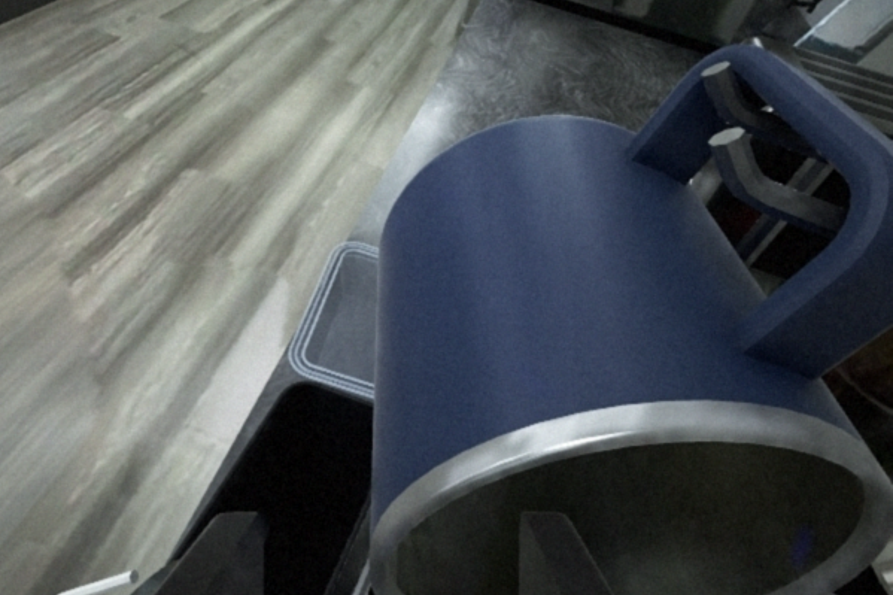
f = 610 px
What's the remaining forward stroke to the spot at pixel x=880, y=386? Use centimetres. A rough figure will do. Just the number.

30

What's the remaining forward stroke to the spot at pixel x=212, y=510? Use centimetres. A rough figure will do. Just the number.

14

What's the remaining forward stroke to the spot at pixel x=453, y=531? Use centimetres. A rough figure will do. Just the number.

5

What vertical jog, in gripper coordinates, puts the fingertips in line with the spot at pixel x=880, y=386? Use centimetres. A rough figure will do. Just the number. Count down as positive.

3

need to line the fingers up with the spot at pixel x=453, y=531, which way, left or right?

right

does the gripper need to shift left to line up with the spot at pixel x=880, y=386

No.

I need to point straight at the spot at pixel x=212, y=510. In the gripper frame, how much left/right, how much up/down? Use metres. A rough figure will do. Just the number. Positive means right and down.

-0.08, 0.05

